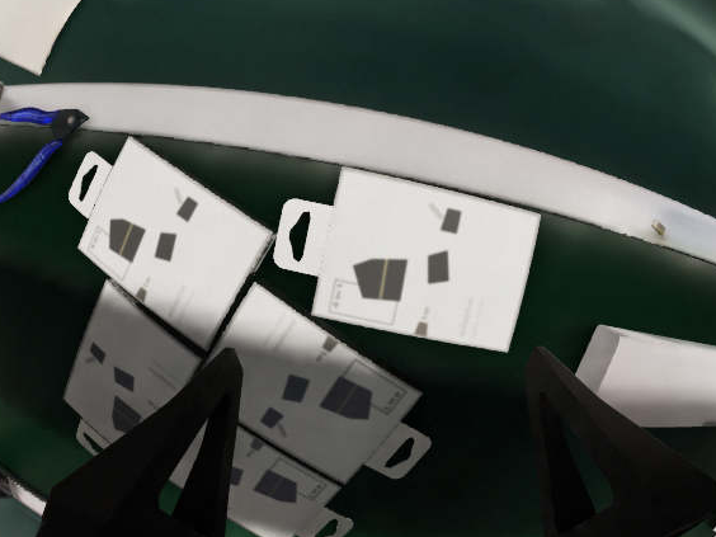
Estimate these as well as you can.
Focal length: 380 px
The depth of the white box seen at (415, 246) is 23.3 centimeters.
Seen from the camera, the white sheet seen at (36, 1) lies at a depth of 22.6 centimeters.
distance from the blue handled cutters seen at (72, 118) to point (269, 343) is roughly 24.1 centimeters
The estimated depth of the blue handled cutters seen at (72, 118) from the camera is 23.4 centimeters.
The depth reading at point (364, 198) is 23.0 centimeters.
